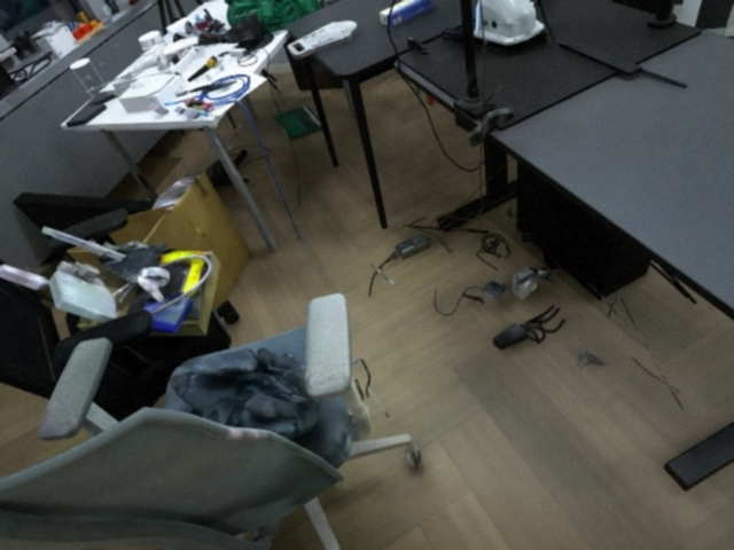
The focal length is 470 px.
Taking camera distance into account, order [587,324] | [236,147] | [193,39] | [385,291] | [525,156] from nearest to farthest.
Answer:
[525,156], [587,324], [385,291], [193,39], [236,147]

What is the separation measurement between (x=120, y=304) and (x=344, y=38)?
1256 millimetres

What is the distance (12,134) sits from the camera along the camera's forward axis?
87.82 inches

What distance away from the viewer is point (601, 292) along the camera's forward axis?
1.683 m

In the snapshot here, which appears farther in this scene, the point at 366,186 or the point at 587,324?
the point at 366,186

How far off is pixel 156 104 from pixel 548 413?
5.841 ft

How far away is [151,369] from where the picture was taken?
135.4cm

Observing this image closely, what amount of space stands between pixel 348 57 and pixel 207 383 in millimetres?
1260

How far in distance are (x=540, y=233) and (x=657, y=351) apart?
0.587m

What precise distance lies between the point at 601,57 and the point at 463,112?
402 mm

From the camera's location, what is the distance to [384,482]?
1.473 m

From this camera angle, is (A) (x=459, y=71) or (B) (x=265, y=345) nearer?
(B) (x=265, y=345)

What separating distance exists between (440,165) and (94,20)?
2.057 meters

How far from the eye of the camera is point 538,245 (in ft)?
6.344

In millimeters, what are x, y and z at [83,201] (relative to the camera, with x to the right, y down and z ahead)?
(-1245, -325, 2083)

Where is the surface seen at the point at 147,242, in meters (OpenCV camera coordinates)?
(-0.799, -0.119, 1.726)

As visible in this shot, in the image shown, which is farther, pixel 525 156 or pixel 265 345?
pixel 265 345

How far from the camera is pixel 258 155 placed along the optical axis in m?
2.906

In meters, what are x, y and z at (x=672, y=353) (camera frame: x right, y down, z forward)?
(0.987, 0.254, 1.532)

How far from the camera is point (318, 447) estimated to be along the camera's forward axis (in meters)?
1.049

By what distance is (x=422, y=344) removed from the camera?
5.797 ft

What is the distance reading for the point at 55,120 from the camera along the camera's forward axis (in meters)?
2.412

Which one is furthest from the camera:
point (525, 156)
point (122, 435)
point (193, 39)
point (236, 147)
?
point (236, 147)
